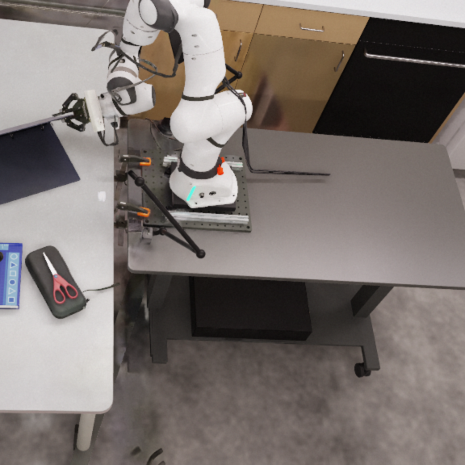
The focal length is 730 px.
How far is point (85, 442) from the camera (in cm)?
254.7
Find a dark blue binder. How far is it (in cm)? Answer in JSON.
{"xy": [20, 154], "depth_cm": 243.0}
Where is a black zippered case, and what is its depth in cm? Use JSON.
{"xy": [43, 274], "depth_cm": 214.8}
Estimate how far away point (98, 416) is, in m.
2.679
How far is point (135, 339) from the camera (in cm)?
297.3
